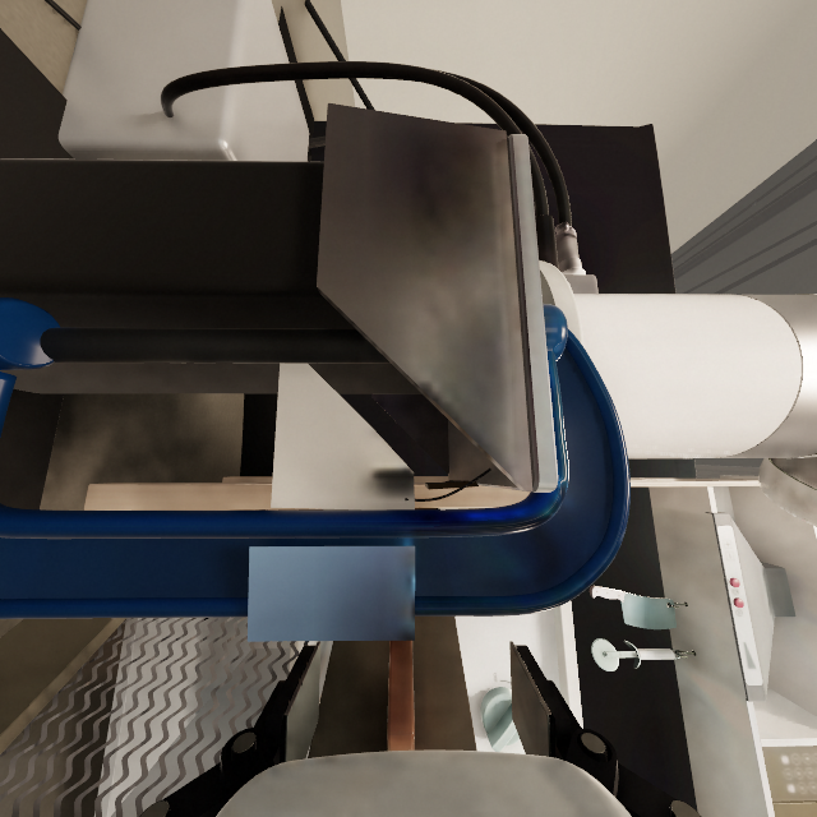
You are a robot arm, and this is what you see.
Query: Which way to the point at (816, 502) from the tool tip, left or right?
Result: right
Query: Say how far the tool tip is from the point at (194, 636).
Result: approximately 156 mm
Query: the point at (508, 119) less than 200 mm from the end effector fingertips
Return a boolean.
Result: false
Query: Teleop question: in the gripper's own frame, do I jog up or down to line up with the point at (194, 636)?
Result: down
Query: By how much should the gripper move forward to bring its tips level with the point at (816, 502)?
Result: approximately 49 mm
